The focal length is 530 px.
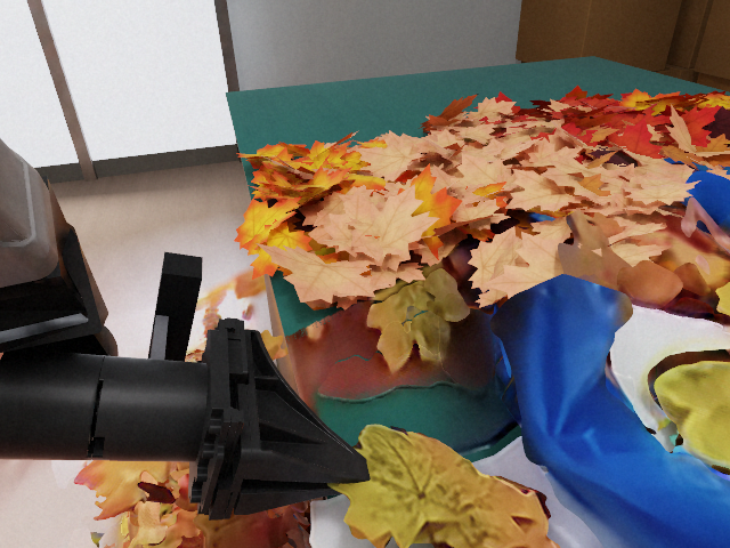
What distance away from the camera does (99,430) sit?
0.270 m

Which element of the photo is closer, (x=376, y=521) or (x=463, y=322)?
(x=376, y=521)

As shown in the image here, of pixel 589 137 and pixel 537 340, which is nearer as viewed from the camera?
pixel 537 340

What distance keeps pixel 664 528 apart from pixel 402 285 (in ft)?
1.110

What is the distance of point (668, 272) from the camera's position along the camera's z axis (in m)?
0.398

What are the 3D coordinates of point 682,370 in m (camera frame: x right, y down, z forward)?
(0.199, 0.060, 0.339)

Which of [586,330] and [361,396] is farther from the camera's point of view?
[361,396]

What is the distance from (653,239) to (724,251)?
0.058 meters

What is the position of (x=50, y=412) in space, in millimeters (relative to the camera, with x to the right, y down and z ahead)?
(-156, 69, 261)

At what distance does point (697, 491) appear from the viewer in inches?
10.65

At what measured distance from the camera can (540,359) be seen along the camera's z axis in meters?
0.317

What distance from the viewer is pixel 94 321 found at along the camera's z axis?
0.890ft

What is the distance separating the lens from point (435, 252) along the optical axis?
60.2 centimetres

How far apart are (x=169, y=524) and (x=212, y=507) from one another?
1.688 feet

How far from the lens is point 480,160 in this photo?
2.269ft

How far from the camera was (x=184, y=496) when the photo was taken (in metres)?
0.650

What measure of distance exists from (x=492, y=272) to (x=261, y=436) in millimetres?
327

